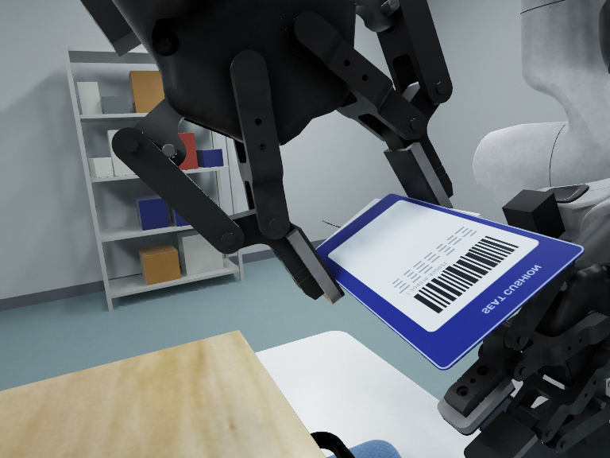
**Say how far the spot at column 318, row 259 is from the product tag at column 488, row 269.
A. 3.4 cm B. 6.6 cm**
B

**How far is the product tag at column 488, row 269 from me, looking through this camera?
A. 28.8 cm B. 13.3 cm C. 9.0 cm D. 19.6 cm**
B

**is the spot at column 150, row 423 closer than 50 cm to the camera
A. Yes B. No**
A

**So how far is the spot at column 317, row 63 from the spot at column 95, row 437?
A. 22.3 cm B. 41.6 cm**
A

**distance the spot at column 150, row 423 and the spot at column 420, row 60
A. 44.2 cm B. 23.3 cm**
B

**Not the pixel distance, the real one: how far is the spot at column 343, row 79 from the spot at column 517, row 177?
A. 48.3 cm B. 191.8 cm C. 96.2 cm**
A

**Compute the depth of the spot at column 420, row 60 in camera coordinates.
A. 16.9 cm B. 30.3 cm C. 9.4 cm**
A

